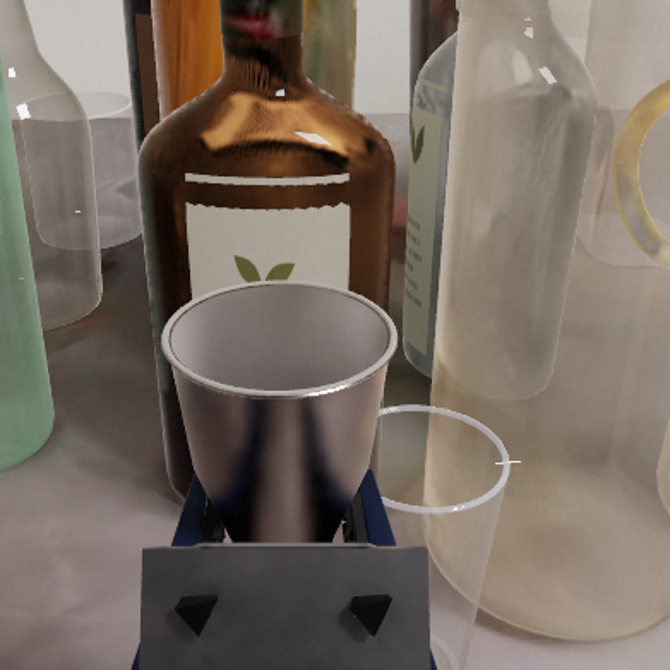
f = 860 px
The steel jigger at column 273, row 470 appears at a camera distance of 14.7 cm.
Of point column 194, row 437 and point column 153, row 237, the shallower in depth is point column 194, row 437.
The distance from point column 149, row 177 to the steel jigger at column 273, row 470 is 18.0 cm.
